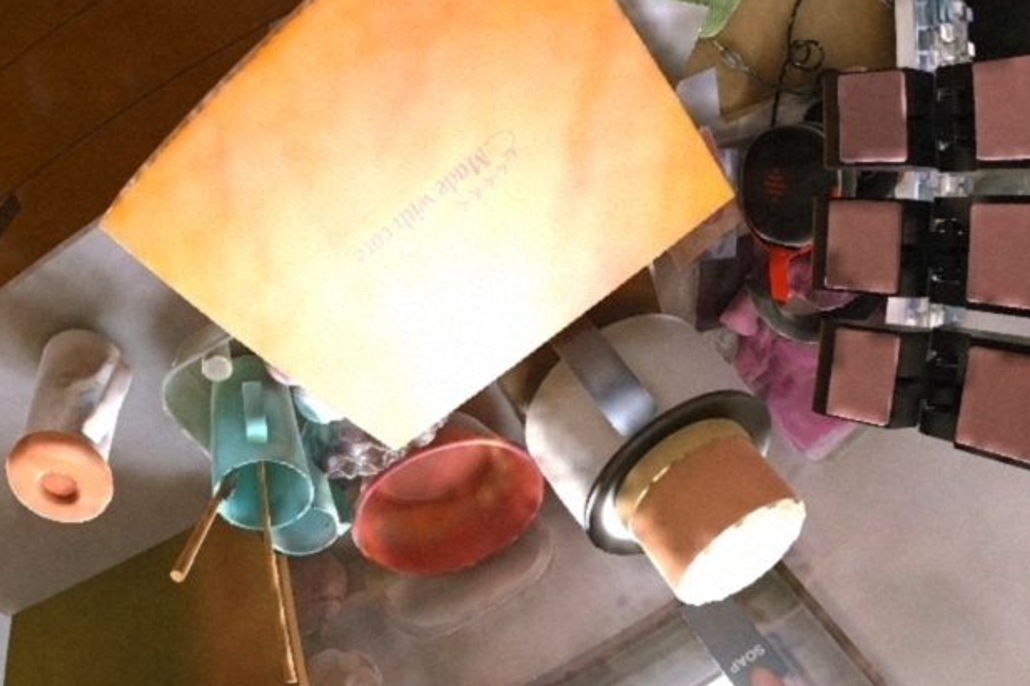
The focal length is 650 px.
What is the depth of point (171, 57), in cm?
94.4
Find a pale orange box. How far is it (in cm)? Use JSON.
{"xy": [439, 232], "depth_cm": 37.5}
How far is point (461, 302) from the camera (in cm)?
40.4
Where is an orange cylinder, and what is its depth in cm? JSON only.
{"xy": [735, 491], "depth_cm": 39.0}
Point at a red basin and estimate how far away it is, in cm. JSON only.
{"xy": [446, 494], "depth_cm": 66.2}
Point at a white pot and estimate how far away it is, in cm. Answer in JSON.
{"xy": [585, 381], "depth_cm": 42.5}
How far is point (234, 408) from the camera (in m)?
0.434
